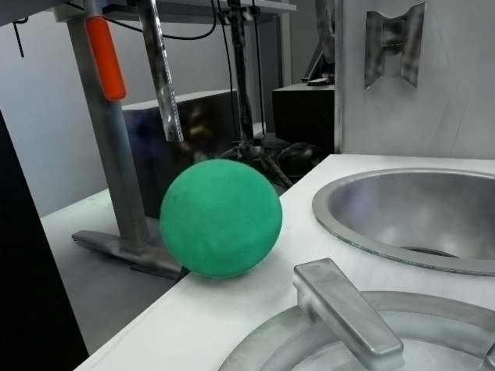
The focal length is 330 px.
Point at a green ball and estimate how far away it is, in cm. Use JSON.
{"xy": [210, 214], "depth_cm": 15.4}
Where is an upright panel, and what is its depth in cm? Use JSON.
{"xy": [333, 52], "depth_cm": 37.3}
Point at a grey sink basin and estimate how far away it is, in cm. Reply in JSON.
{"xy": [425, 199], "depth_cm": 29.3}
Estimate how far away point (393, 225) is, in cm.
29.6
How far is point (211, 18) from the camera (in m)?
1.30
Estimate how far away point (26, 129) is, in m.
1.47
